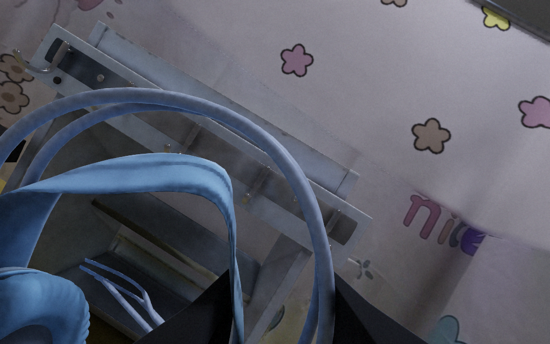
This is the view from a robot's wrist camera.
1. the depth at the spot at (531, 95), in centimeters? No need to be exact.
Its depth is about 50 centimeters.
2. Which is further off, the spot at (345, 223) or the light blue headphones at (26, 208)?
The spot at (345, 223) is more distant.
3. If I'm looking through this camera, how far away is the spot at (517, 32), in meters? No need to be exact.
About 0.51 meters.
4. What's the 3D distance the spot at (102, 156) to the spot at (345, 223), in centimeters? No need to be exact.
About 35 centimeters.
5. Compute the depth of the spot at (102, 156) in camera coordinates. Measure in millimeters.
Close to 347 millimeters.
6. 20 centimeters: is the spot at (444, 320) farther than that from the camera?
yes
